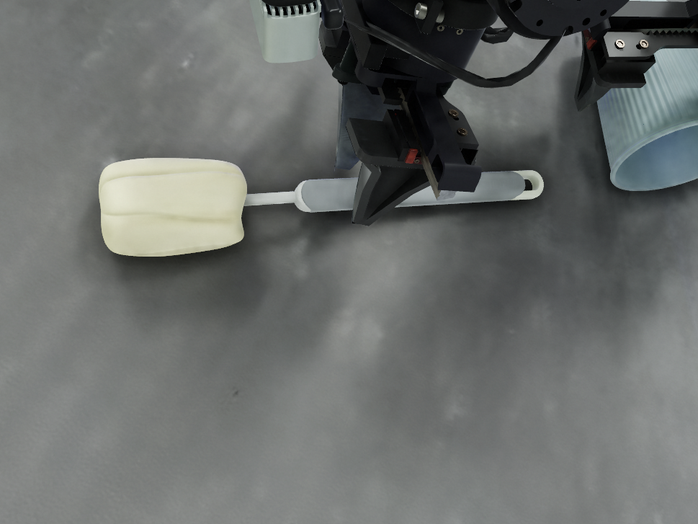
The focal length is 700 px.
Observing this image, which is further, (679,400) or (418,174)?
(679,400)

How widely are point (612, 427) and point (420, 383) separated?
0.122m

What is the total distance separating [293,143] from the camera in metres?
0.441

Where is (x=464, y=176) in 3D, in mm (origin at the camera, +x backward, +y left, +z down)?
(-296, -48, -36)

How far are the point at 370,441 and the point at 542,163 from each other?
8.51 inches

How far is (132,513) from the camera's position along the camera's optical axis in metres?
0.366

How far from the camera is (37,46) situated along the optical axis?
427 mm

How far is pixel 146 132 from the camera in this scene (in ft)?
1.395

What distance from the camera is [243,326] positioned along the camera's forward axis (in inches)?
15.88

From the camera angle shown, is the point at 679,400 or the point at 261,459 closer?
the point at 261,459

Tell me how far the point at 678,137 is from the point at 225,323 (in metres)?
0.327

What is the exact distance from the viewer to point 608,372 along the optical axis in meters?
0.437

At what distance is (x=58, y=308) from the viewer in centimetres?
38.7

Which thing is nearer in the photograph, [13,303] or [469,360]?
[13,303]

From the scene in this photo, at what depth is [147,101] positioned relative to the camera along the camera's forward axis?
0.431m

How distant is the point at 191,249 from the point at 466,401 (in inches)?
7.17

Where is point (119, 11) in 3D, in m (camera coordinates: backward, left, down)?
(-0.444, 0.145, -0.158)
